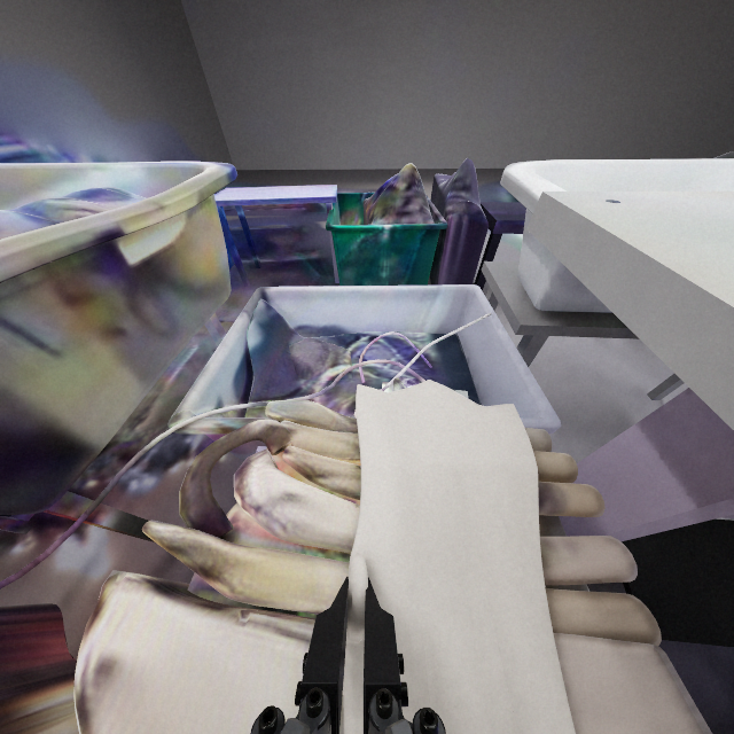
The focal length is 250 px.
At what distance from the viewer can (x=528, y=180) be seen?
1.335 ft

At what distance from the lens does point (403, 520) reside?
0.541ft

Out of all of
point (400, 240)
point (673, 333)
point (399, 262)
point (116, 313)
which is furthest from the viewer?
point (399, 262)

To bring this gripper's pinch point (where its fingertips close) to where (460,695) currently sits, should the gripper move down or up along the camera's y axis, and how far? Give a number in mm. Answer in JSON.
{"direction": "down", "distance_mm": 33}

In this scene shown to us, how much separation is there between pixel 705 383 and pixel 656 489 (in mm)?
183

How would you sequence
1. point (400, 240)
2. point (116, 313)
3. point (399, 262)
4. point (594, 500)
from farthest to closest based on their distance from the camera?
1. point (399, 262)
2. point (400, 240)
3. point (116, 313)
4. point (594, 500)

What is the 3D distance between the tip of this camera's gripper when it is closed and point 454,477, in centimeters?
9.1

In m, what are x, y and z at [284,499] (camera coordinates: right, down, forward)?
(-0.059, 0.095, 0.178)

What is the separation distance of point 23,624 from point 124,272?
430mm

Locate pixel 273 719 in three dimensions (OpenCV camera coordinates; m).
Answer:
(-0.027, 0.101, 0.071)

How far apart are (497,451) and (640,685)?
12.7 centimetres

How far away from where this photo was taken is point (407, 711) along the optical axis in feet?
0.366

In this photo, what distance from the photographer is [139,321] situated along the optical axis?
0.431 meters

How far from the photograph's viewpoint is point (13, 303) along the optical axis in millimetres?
273

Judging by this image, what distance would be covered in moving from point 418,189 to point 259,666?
1581 millimetres

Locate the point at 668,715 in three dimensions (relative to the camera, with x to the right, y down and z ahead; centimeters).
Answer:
(15.0, 17.3, 12.3)

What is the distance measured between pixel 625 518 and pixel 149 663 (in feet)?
1.382

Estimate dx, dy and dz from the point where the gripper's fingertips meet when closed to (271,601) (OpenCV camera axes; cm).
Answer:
(-5.2, 2.0, 0.6)

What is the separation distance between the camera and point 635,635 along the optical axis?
5.75 inches

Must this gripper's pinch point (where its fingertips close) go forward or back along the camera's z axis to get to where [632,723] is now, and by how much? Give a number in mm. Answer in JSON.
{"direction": "back", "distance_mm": 21}

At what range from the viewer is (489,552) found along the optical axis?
157 millimetres

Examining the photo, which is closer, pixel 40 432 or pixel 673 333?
pixel 673 333

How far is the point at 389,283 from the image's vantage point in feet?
4.739

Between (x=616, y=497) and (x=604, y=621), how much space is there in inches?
7.55

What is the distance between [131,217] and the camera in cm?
33.2

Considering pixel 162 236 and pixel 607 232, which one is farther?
pixel 162 236

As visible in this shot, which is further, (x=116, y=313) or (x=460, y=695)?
(x=116, y=313)
